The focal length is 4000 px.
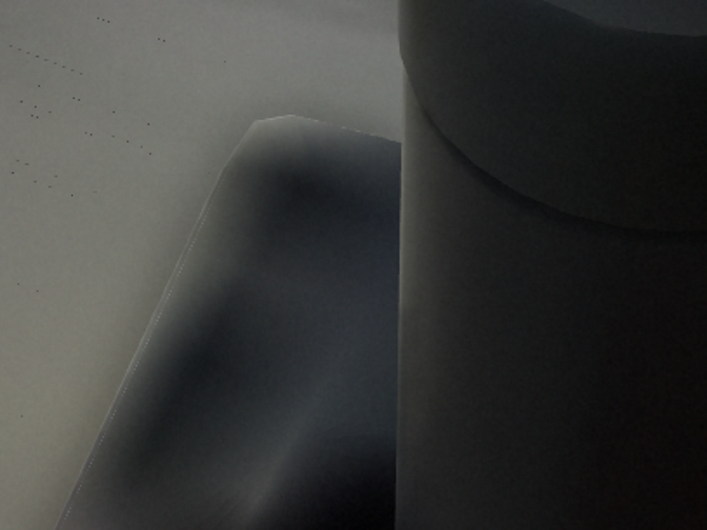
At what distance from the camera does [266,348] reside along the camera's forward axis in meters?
0.707

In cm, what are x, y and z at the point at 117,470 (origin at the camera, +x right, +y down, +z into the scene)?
(-4.1, 3.5, 69.1)

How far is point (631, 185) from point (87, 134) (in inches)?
11.44

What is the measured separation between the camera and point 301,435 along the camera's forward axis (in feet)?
2.281

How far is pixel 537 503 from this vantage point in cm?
53.2

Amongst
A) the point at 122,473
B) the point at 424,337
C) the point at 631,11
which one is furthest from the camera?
the point at 122,473

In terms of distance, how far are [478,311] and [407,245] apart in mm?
20

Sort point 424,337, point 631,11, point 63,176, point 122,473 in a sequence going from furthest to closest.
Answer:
1. point 63,176
2. point 122,473
3. point 424,337
4. point 631,11

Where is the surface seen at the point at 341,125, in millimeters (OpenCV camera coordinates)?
(-2, -26, 752)

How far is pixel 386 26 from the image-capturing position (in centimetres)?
76.8

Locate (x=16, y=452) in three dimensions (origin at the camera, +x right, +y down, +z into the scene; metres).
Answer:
(-0.059, 0.033, 0.706)

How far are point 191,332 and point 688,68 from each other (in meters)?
0.263

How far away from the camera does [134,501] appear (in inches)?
27.03

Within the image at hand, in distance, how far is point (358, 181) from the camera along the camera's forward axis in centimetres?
73.0

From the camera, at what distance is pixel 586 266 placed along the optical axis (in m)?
0.489

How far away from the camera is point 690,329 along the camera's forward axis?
0.496 m

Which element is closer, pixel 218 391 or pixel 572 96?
pixel 572 96

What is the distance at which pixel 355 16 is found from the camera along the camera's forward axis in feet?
2.525

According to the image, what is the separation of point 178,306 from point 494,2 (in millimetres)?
258

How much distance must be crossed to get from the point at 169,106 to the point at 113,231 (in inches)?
1.25

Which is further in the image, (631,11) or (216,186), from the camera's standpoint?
(216,186)

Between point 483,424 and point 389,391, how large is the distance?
0.574 ft
